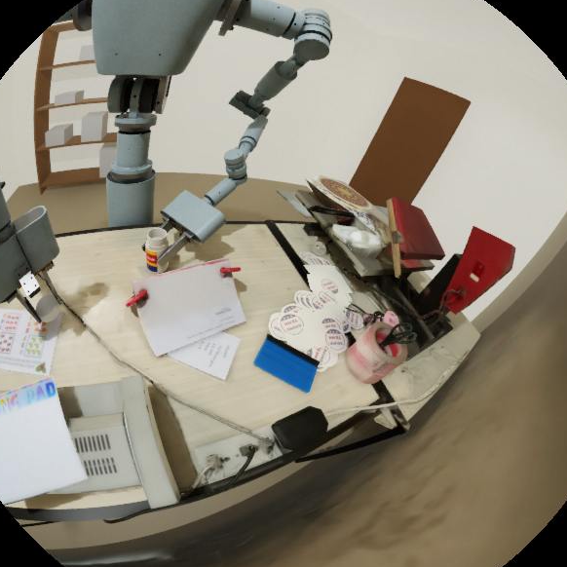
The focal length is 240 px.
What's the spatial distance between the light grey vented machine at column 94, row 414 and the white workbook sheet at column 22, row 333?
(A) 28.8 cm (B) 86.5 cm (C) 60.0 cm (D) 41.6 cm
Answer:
(A)
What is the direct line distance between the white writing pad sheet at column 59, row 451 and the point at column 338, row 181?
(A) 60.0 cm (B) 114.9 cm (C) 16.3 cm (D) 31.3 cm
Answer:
(B)
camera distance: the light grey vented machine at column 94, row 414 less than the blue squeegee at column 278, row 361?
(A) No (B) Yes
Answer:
(B)
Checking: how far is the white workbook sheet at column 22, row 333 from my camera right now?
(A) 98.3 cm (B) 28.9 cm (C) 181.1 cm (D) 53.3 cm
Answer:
(B)
